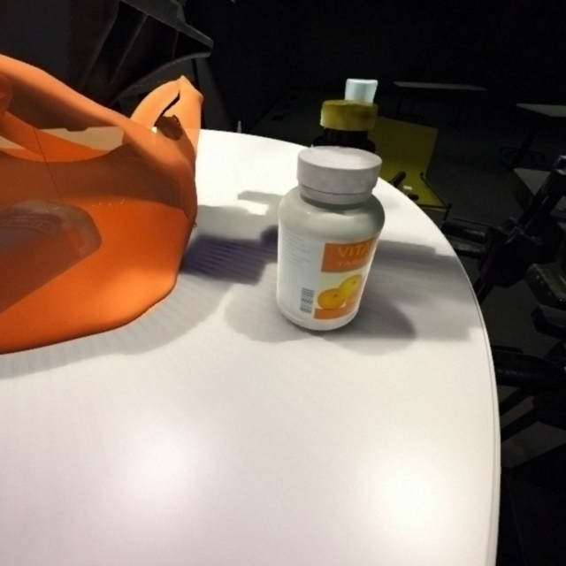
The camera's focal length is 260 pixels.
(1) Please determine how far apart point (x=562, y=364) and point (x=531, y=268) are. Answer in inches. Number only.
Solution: 5.2
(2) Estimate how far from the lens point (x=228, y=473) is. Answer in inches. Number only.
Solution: 4.2
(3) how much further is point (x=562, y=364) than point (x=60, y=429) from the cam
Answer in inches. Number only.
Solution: 3.6
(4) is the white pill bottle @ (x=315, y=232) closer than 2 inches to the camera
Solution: No
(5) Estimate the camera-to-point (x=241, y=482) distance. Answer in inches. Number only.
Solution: 4.1
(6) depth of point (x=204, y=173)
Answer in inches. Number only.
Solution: 15.3
